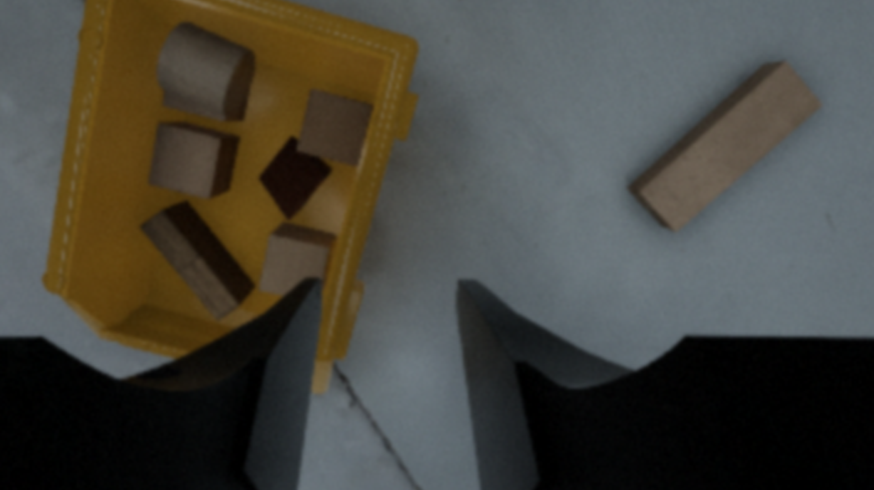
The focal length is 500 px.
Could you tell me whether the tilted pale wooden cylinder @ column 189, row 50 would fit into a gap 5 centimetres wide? Yes
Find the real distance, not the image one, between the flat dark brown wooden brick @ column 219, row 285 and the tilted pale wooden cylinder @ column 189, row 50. Approx. 11.1 centimetres
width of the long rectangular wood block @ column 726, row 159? Approx. 3.4 centimetres
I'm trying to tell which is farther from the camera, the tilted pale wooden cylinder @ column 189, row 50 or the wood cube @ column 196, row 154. The wood cube
